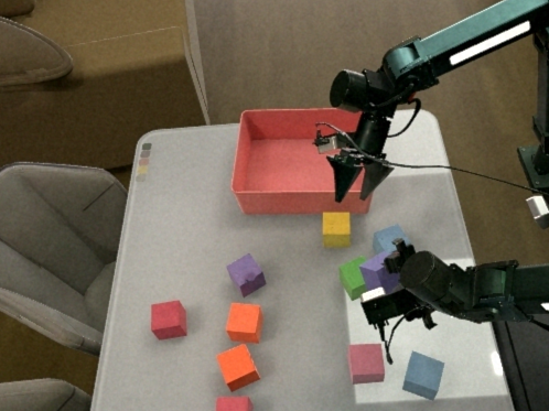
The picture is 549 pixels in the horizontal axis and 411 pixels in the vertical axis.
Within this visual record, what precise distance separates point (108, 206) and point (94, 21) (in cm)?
130.7

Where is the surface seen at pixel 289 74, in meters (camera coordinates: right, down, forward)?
(0.078, -0.668, 2.620)

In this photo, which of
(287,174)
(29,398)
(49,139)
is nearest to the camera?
(29,398)

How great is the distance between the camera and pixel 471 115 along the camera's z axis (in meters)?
2.331

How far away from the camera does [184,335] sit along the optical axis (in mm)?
1062

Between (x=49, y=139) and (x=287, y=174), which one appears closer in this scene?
(x=287, y=174)

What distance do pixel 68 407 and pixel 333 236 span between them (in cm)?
65.4

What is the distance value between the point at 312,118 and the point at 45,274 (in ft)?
2.580

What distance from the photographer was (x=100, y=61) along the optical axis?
75.74 inches

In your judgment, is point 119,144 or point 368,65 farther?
point 368,65

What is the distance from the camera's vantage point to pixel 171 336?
3.472ft

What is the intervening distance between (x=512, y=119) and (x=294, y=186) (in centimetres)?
150.3

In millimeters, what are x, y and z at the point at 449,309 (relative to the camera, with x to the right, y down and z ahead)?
(251, 149, 713)

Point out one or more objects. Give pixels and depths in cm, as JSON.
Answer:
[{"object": "pink block", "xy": [368, 355], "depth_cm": 93.7}, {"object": "yellow block", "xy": [340, 231], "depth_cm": 110.1}, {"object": "purple block", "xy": [245, 268], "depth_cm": 107.6}, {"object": "orange block", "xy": [235, 364], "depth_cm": 95.7}, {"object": "blue block", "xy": [422, 376], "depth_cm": 90.4}]

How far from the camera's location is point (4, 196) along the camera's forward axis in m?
1.202

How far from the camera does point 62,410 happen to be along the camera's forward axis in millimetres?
1044

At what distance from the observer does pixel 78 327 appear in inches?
46.89

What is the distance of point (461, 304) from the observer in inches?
27.57
